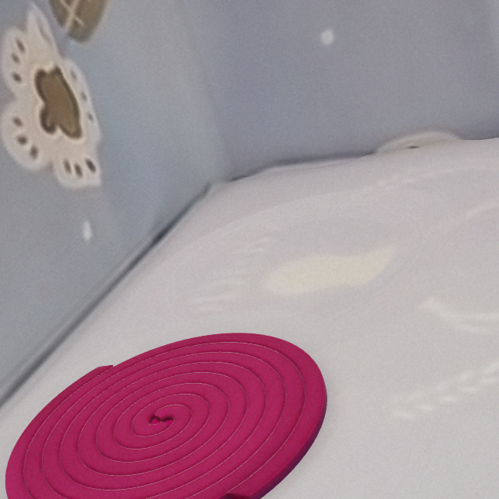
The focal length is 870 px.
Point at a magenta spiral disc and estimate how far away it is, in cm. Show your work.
Pixel: (102, 469)
Edges: (5, 488), (326, 387)
Size in pixels = sqrt((326 - 5)^2 + (488 - 387)^2) = 337 px
Physical size: about 12.4 cm
Distance = focal length * physical size / size in pixels = 870 * 12.4 / 337 = 32.0 cm
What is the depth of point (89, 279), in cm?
44.7
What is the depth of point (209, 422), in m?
0.319
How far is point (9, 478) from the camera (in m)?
0.328
